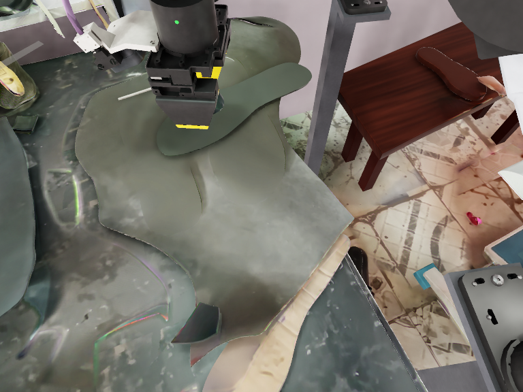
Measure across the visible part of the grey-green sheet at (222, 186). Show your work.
Actual size ~ 22.5 cm
Edges: (135, 238), (291, 147)
Size in pixels = sqrt((291 - 135)**2 + (238 - 147)**2) = 181 px
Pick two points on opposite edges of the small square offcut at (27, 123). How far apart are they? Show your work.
Actual size ~ 3.1 cm
Edges: (14, 124), (36, 123)
Size in pixels = sqrt((36 - 14)**2 + (124 - 123)**2) = 22 px
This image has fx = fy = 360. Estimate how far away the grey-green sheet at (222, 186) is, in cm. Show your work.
Depth = focal length * actual size / size in pixels = 360 * 22.5 / 181 = 44.8 cm
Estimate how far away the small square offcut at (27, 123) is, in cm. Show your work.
Depth = focal length * actual size / size in pixels = 360 * 3.1 / 22 = 50.7 cm
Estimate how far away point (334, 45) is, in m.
0.74
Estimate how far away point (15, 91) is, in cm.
43.2
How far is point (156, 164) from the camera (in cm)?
46.7
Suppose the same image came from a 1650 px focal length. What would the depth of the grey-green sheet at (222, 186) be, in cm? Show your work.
Depth = focal length * actual size / size in pixels = 1650 * 22.5 / 181 = 205.1 cm
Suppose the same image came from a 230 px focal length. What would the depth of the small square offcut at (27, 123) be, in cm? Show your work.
Depth = focal length * actual size / size in pixels = 230 * 3.1 / 22 = 32.4 cm
